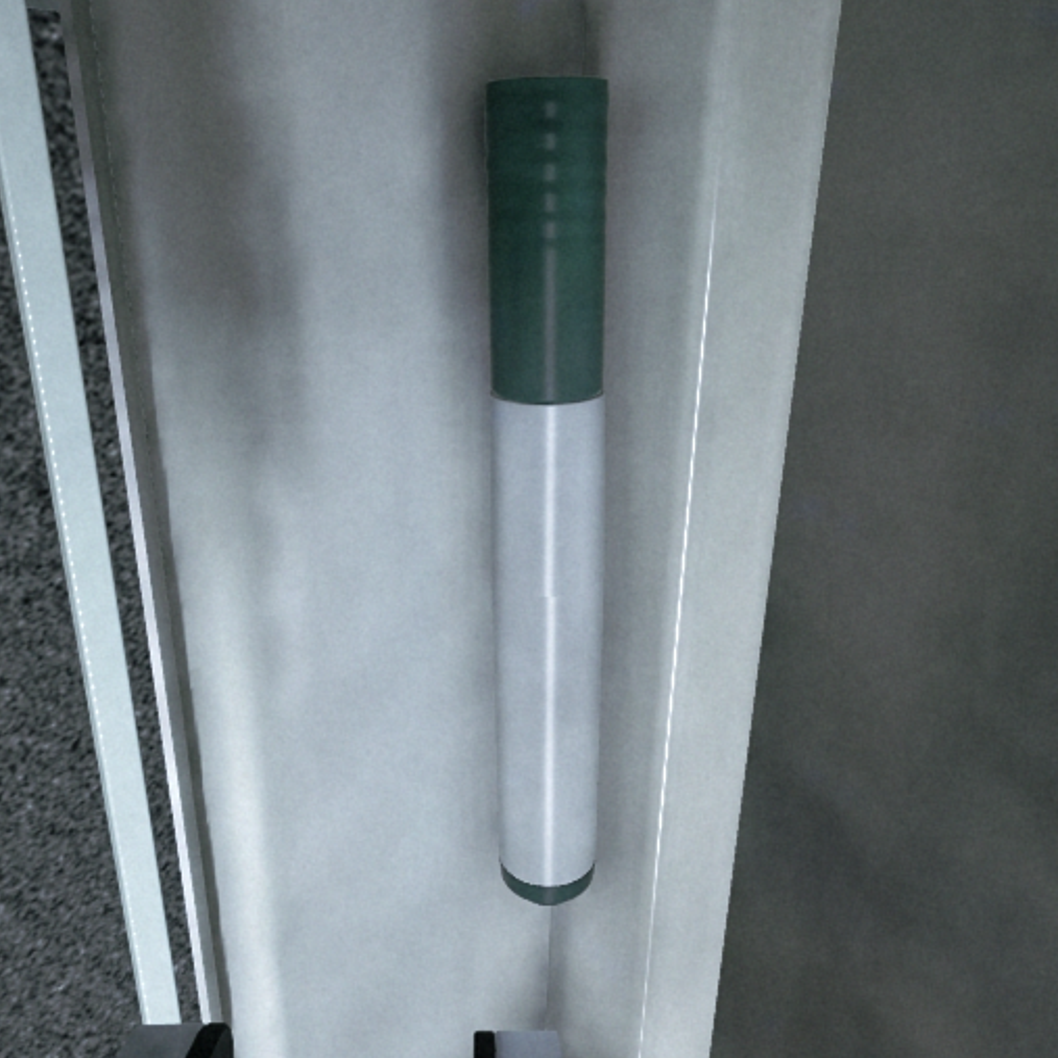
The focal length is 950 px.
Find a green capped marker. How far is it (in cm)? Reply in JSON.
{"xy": [539, 451], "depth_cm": 13.8}
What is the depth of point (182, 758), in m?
0.128
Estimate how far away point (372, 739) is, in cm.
15.4
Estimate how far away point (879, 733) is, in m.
0.478
